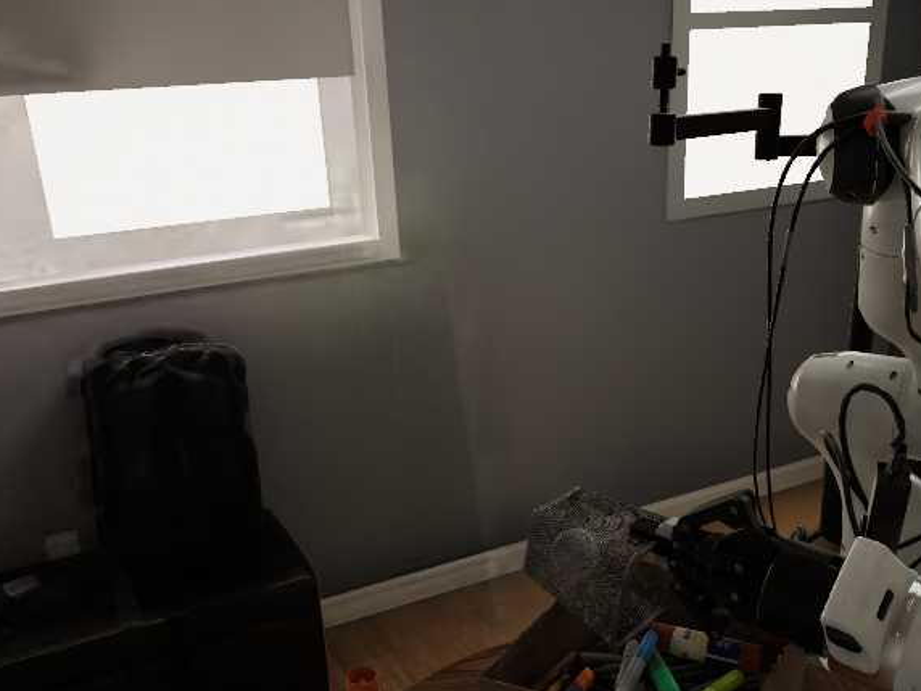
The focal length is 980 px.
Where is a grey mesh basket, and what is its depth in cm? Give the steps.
Location: (545, 530)
Edges: (547, 502), (667, 606)
Apparent size = √((667 - 547)² + (606 - 502)²) = 159 px
Actual size ≈ 14.6 cm
Distance = focal length · actual size / apparent size = 980 · 14.6 / 159 = 90.0 cm
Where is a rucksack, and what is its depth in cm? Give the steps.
Location: (179, 406)
Edges: (90, 463), (255, 445)
Apparent size = √((255 - 90)² + (463 - 445)²) = 166 px
Actual size ≈ 36.2 cm
Distance = focal length · actual size / apparent size = 980 · 36.2 / 166 = 213.7 cm
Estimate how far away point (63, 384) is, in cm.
223.2
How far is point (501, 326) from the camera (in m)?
2.726
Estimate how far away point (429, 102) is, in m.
2.419
